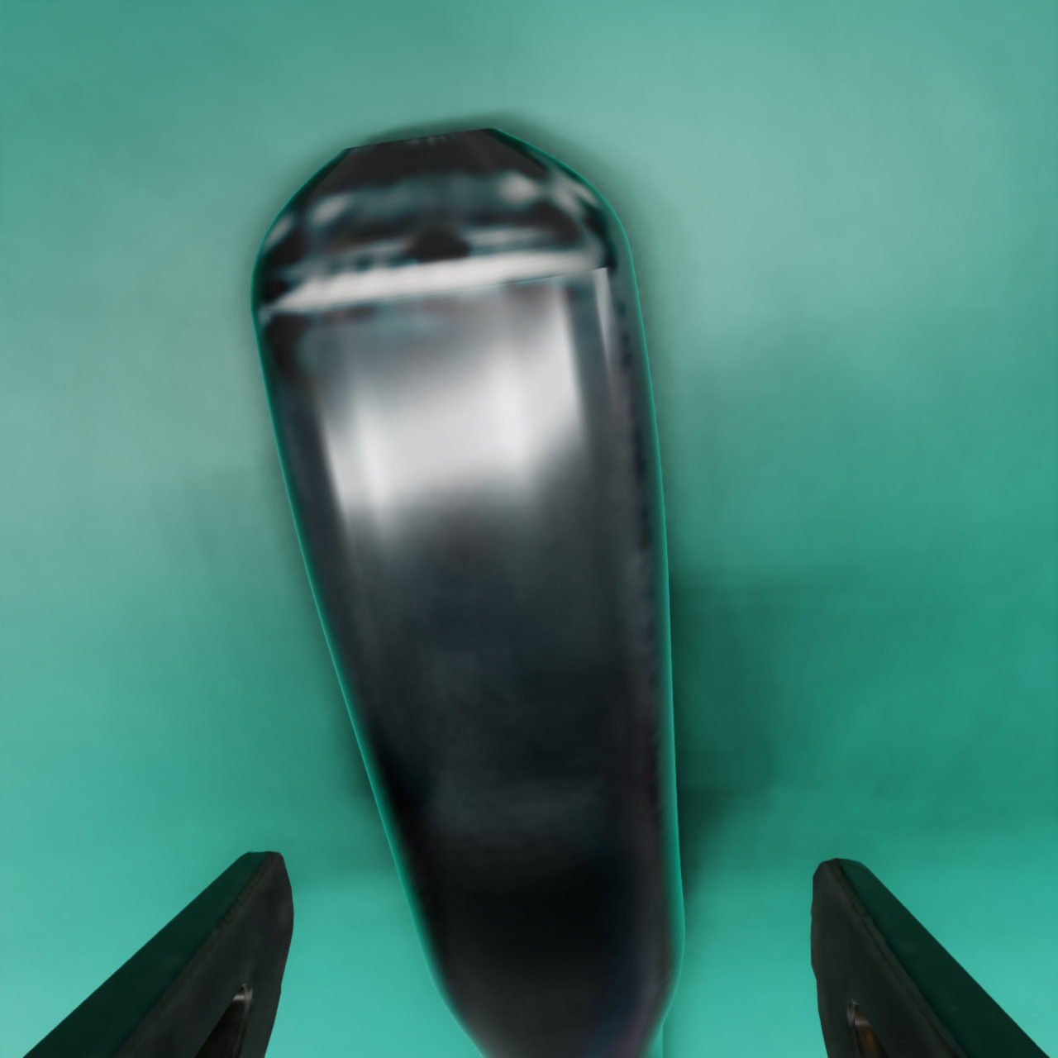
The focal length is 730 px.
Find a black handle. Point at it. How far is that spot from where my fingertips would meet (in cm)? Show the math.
Where the fingertips would meet: pixel (547, 883), depth ~ 9.7 cm
Black handle: pixel (475, 577), depth ~ 7.6 cm
Ahead = object depth - fingertip depth = 7.6 - 9.7 = -2.1 cm
Right of the fingertips ~ -0.8 cm
Down from the fingertips ~ -4.2 cm
Straight-line distance = sqrt(ahead**2 + right**2 + down**2) = sqrt((-2.1)**2 + (-0.8)**2 + (-4.2)**2) = 4.8 cm
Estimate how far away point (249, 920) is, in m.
0.09
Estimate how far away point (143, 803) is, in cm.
11.6
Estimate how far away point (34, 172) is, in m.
0.07
